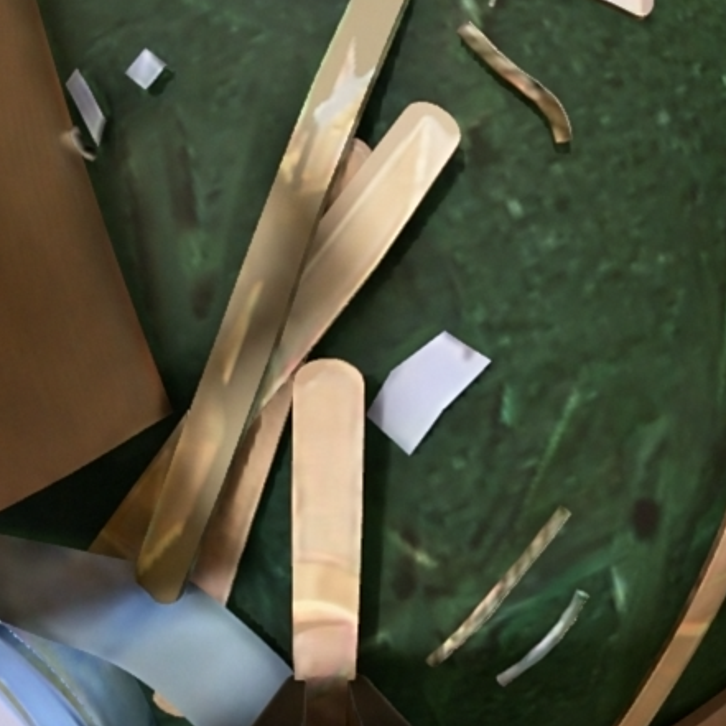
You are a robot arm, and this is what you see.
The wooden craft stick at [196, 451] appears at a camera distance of 8.7 cm.
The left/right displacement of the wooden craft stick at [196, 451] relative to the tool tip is 2.1 cm left.
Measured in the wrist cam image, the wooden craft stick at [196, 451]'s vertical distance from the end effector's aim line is 4.7 cm up.
